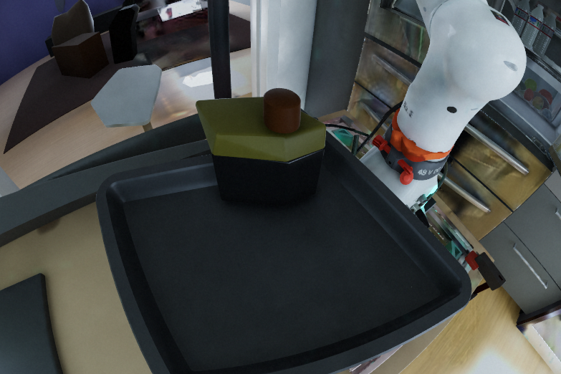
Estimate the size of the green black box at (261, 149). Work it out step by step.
Actual size: about 12.4 cm
Opposite edges: (212, 157), (325, 139)
Size in pixels = sqrt((325 - 212)^2 + (157 - 139)^2) = 114 px
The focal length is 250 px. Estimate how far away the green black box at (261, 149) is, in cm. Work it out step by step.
Distance from the camera = focal length * actual size / size in pixels = 250 * 12.4 / 114 = 27.2 cm
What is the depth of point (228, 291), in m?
0.257
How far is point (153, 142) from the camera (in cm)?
54.4
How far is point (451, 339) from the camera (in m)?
0.887
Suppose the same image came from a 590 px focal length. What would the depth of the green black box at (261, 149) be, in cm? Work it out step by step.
Distance from the camera = focal length * actual size / size in pixels = 590 * 12.4 / 114 = 64.2 cm
